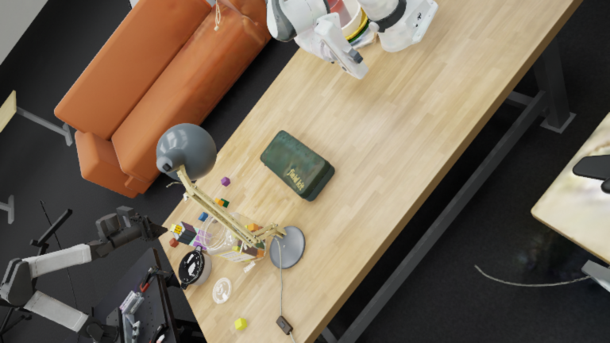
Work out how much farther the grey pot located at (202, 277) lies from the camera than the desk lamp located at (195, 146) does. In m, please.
0.38 meters

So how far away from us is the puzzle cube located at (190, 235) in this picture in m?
1.42 meters

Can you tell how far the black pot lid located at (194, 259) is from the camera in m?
1.38 meters

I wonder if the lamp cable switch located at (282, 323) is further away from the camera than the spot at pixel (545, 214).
yes

